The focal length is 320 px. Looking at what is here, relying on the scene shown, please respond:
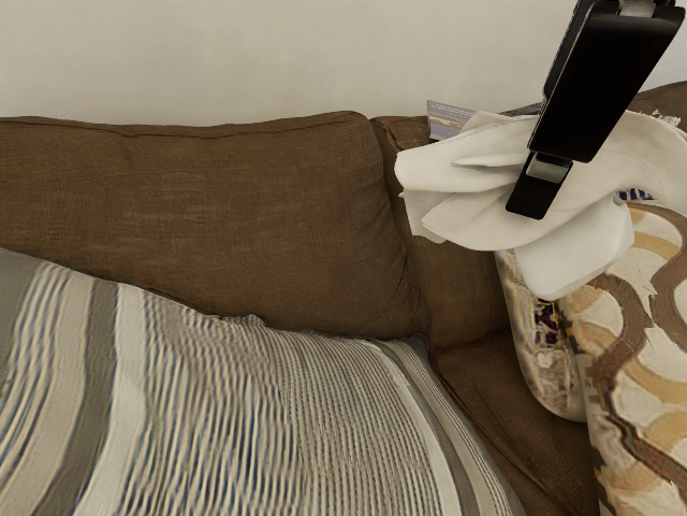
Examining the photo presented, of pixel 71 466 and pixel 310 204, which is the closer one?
pixel 71 466

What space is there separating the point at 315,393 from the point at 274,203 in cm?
28.3

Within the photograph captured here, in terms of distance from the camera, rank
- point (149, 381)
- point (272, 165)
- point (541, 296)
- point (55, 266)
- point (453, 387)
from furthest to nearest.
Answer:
1. point (453, 387)
2. point (272, 165)
3. point (55, 266)
4. point (149, 381)
5. point (541, 296)

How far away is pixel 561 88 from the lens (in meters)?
0.131

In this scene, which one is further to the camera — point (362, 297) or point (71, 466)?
point (362, 297)

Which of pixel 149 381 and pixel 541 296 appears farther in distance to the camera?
pixel 149 381

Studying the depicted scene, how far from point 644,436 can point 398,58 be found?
0.833 m

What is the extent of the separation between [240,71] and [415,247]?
0.504 metres

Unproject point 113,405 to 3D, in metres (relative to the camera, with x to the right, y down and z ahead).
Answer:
(-0.191, 0.122, 0.269)

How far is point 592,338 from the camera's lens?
1.218 feet

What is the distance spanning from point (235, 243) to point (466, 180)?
1.130ft

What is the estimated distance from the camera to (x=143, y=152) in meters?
0.457

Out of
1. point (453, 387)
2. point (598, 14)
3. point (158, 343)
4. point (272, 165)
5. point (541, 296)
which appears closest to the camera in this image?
point (598, 14)

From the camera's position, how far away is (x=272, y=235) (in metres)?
0.483

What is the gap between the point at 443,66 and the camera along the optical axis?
857mm

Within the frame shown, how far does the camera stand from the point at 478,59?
89.3 centimetres

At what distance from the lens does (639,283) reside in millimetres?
358

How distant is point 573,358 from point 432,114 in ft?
1.682

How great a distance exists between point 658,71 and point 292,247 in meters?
1.668

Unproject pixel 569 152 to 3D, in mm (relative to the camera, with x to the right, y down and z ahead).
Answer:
(103, -48, 148)

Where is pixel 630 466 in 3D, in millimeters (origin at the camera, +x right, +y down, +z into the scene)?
(292, 211, 330)

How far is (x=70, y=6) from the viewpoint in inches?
20.70

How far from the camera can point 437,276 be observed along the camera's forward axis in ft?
2.028
